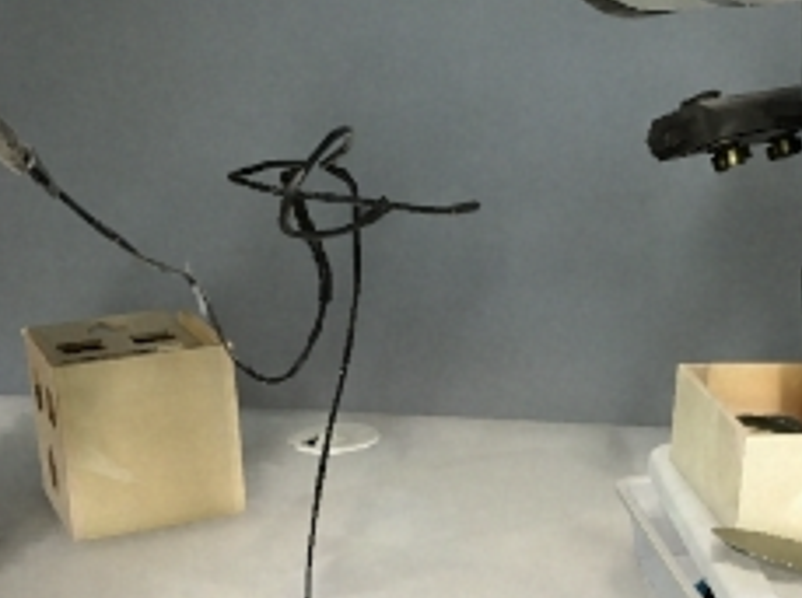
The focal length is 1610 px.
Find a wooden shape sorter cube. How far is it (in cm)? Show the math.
Location: (120, 445)
Edge pixels: (39, 437), (238, 411)
Apparent span = sqrt((238 - 39)^2 + (437 - 411)^2) = 201 px
Physical span ≈ 16.8 cm
Distance = focal length * physical span / apparent span = 1610 * 16.8 / 201 = 134.6 cm
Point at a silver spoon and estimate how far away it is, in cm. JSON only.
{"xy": [786, 554], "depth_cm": 84.0}
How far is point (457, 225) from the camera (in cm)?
145.7
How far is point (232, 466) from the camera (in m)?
1.290
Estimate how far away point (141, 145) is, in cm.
152.7
